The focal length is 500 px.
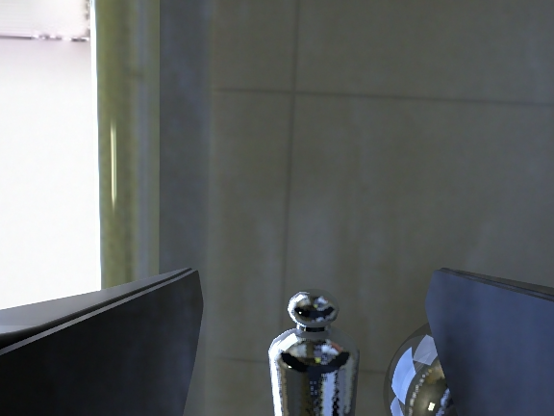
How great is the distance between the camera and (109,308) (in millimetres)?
55

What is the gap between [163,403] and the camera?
0.253 ft

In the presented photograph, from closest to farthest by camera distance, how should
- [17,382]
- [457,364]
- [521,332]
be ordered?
1. [17,382]
2. [521,332]
3. [457,364]

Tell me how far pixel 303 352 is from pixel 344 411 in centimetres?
1.6

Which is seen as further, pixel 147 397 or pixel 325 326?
pixel 325 326

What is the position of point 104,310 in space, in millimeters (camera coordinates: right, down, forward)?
(-18, 11, 53)

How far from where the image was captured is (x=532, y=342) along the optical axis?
6.3cm

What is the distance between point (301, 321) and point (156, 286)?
1.60 inches

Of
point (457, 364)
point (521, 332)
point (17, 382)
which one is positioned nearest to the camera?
point (17, 382)

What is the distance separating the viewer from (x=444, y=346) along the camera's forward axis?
0.095 meters

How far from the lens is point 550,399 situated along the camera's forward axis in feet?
0.196

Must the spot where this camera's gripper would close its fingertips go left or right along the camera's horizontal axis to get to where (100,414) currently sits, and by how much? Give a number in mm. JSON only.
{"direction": "left", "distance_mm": 27}

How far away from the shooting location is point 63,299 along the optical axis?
2.27 inches

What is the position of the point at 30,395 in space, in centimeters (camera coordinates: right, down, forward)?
(-1.9, 1.5, 3.9)

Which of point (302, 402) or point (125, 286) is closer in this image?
point (125, 286)

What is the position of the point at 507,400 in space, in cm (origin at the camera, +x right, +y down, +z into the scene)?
(3.3, 2.7, 7.1)

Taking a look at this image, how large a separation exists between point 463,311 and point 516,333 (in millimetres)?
18

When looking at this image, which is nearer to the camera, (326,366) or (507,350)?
(507,350)

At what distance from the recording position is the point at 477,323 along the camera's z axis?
80 millimetres

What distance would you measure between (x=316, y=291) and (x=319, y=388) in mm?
20

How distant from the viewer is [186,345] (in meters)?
0.091

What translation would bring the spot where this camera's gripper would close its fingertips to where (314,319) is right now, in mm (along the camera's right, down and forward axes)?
(0, 7, -2)

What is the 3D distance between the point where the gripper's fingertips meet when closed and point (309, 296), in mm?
3

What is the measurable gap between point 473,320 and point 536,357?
0.019m

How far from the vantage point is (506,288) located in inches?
2.79
